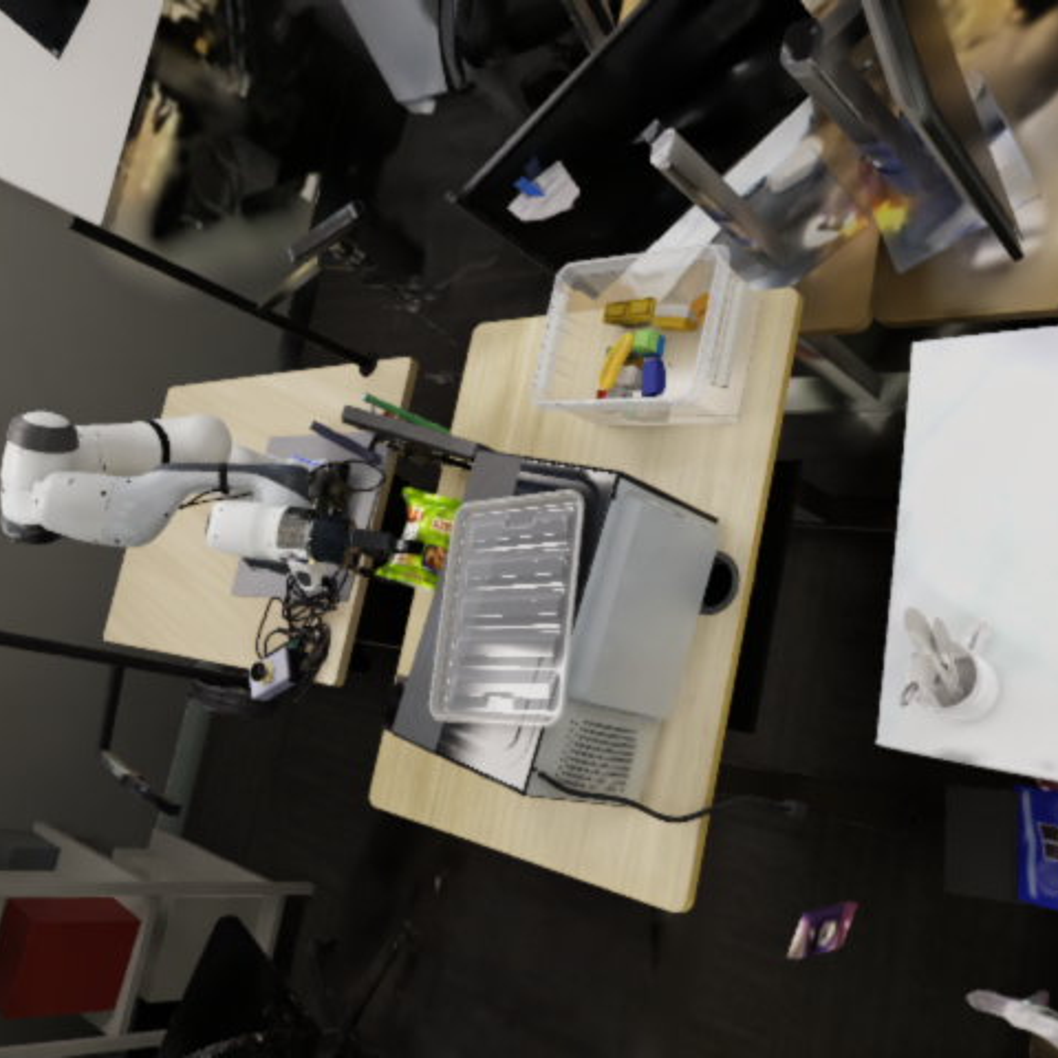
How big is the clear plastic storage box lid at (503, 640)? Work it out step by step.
True size: about 30.8 cm
Opposite edges: (495, 724), (517, 496)
Apparent size = sqrt((517 - 495)^2 + (724 - 496)^2) = 229 px
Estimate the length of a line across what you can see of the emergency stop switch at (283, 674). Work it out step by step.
True size: about 11.0 cm
Opposite edges: (249, 674), (303, 674)
Apparent size = 303 - 249 = 54 px
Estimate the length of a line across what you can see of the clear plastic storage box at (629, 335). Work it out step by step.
True size: about 32.8 cm
Opposite edges: (542, 335), (756, 335)
Apparent size = 756 - 542 = 214 px
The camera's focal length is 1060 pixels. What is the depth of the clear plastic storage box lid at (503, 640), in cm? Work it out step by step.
Distance = focal length * true size / apparent size = 1060 * 30.8 / 229 = 142.6 cm
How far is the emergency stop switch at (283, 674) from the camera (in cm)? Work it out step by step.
Distance = focal length * true size / apparent size = 1060 * 11.0 / 54 = 215.9 cm
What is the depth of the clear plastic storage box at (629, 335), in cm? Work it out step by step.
Distance = focal length * true size / apparent size = 1060 * 32.8 / 214 = 162.5 cm
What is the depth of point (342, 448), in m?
2.32
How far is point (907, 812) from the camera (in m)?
2.06
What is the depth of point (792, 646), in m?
2.40
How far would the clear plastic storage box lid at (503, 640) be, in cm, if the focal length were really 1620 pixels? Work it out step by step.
Distance = focal length * true size / apparent size = 1620 * 30.8 / 229 = 217.9 cm
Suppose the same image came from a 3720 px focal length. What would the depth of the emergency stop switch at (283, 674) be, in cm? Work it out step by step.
Distance = focal length * true size / apparent size = 3720 * 11.0 / 54 = 757.8 cm
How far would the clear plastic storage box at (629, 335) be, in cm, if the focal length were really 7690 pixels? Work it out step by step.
Distance = focal length * true size / apparent size = 7690 * 32.8 / 214 = 1178.7 cm
